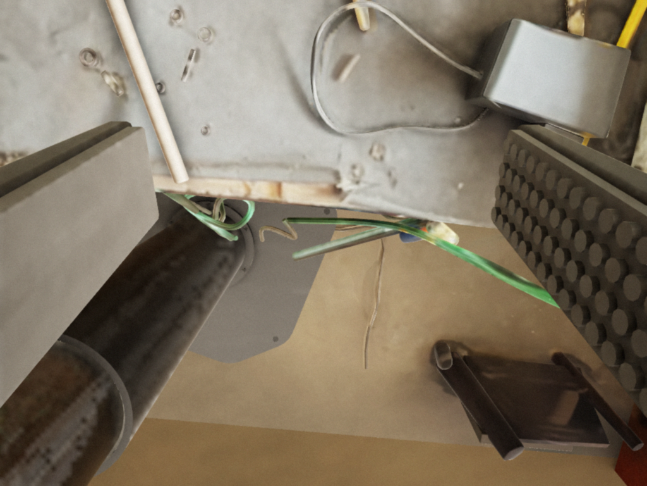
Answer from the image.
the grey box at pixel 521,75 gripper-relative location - 94 mm to the right, 4 mm up, 131 mm forward
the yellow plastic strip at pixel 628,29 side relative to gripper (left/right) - right
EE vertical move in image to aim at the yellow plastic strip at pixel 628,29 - up
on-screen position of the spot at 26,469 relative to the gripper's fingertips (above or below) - below
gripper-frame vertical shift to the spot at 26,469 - 230 mm down
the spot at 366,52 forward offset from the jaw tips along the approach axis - 162 mm
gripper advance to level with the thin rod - 144 mm
